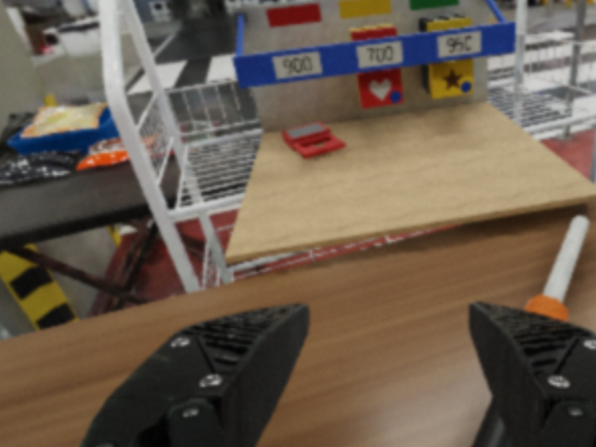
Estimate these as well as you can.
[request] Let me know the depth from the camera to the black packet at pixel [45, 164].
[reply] Roughly 137.0 centimeters from the viewpoint.
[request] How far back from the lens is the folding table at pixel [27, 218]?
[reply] Somewhere near 116.0 centimeters.
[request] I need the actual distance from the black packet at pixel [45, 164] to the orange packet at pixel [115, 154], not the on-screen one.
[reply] Straight line: 17.6 centimeters.
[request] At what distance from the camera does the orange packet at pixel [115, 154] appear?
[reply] Its depth is about 136.2 centimeters.
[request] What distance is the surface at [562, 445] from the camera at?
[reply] It's 7.0 centimeters away.
